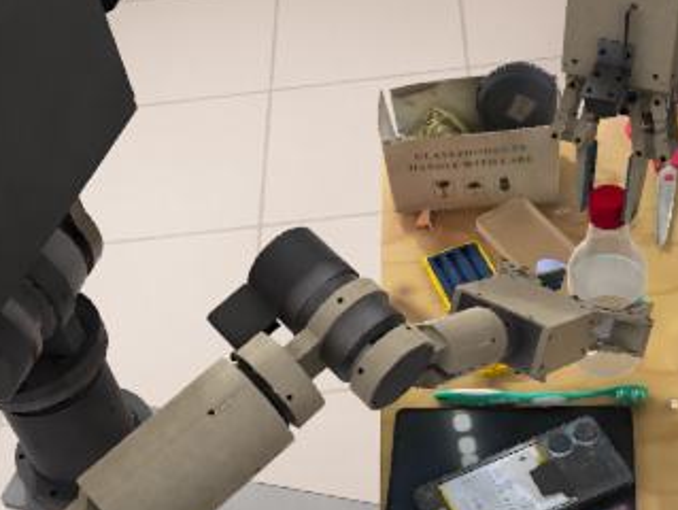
**Question:** What's the depth to the opened phone located at [489, 502]? Give it in m.
**Answer:** 1.00 m.

**Question:** What's the depth to the cardboard box located at [411, 171]? Give it in m.
**Answer:** 1.25 m.

**Question:** What's the depth to the point at [585, 32]? Give it in m.
**Answer:** 0.85 m.

**Question:** What's the depth to the point at [404, 60]? Give it in m.
**Answer:** 2.77 m.

**Question:** What's the depth to the point at [149, 234]? Give it in m.
**Answer:** 2.48 m.

**Question:** What's the depth to the point at [553, 145]? Give it in m.
**Answer:** 1.21 m.

**Question:** Depth of the point at [375, 105] from the viewer? Give it in m.
**Answer:** 2.67 m.

**Question:** Along the viewing direction, how far away is the point at [232, 151]? Give it in m.
**Answer:** 2.63 m.

